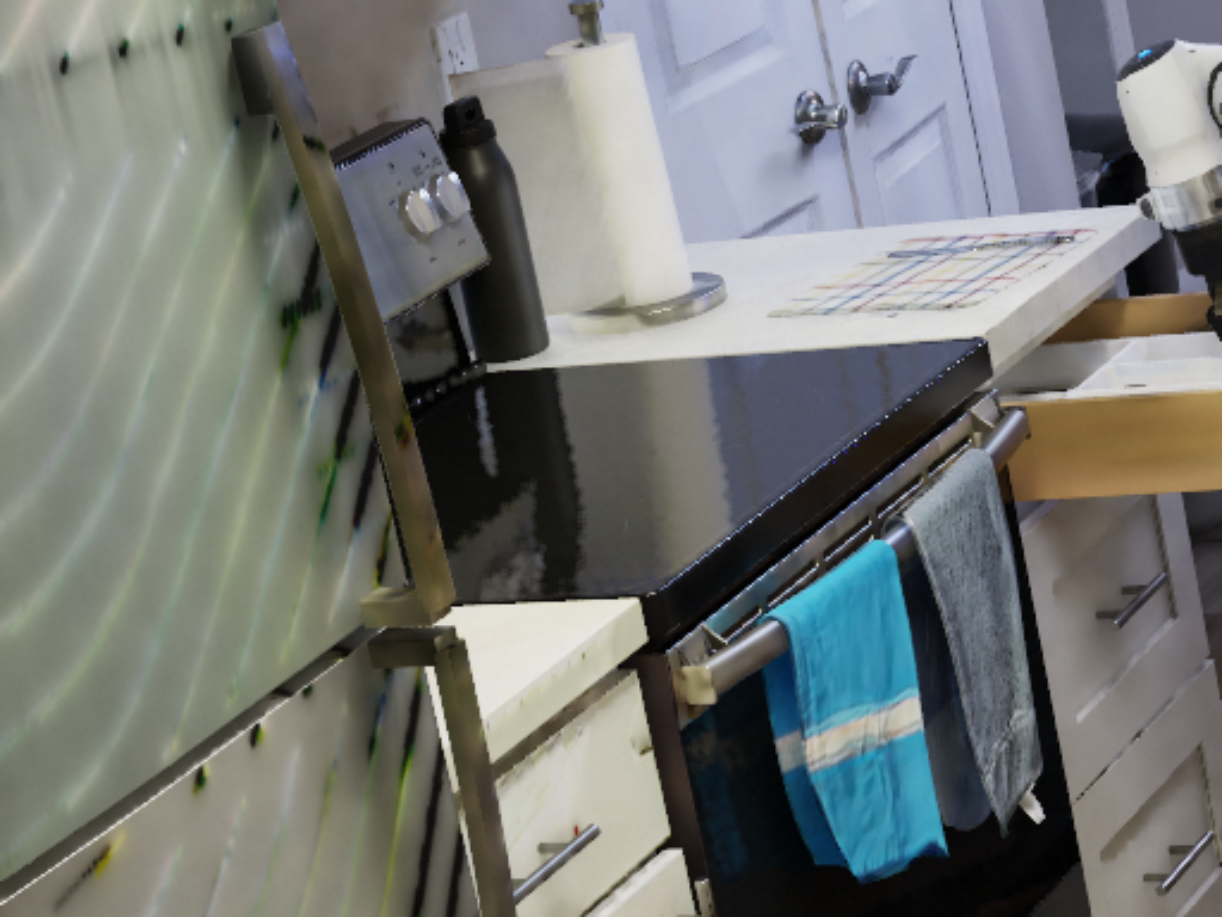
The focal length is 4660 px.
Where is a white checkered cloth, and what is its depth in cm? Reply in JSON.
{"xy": [970, 278], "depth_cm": 480.1}
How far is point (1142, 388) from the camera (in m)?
4.724
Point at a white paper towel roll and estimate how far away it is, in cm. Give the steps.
Position in the image: (705, 294)
Edge pixels: (580, 332), (725, 284)
Span in the image = √((725 − 580)² + (332 − 284)²) = 153 px
Actual span ≈ 16.2 cm
Depth = focal length × actual span ÷ span in the image = 4660 × 16.2 ÷ 153 = 493.4 cm
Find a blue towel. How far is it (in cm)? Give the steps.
Position in the image: (829, 712)
Edge pixels: (823, 575), (874, 880)
Span in the image = √((874 − 823)² + (880 − 575)²) = 309 px
Actual span ≈ 27.5 cm
Depth = focal length × actual span ÷ span in the image = 4660 × 27.5 ÷ 309 = 414.7 cm
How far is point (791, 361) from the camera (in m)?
4.629
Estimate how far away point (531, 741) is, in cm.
381.9
